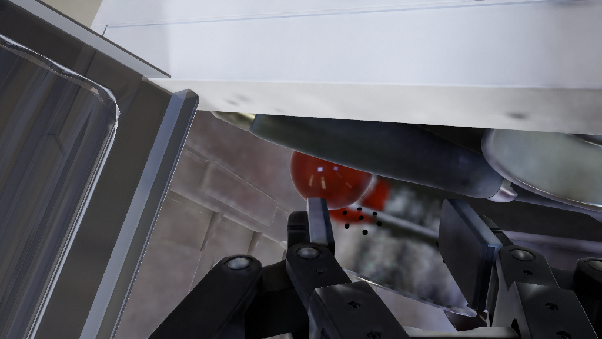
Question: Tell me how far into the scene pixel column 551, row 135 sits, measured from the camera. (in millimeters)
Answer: Roughly 152mm.

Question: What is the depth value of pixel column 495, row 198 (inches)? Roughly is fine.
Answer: Roughly 6in.

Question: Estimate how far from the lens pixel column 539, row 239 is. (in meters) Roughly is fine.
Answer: Roughly 0.30m.

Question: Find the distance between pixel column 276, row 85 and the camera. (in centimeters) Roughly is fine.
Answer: Roughly 10cm.

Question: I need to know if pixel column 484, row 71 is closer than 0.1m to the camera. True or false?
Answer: True.

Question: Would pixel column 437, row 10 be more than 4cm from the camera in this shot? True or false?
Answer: True.

